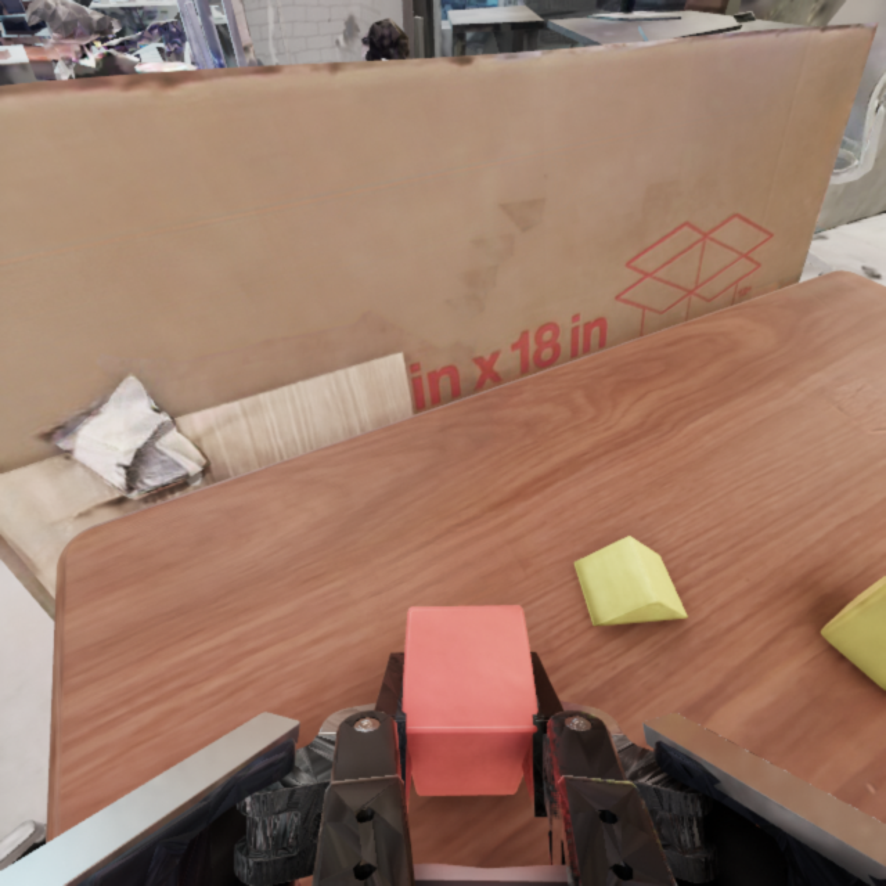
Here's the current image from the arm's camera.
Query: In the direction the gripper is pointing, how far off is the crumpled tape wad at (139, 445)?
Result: 9.5 centimetres
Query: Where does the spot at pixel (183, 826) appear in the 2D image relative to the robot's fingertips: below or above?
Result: Below
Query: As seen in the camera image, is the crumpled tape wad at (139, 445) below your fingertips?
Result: No
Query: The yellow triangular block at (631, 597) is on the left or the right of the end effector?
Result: Right
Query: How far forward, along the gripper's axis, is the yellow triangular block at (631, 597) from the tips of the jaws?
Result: 5.2 centimetres
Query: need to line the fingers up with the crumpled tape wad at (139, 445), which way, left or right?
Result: Left
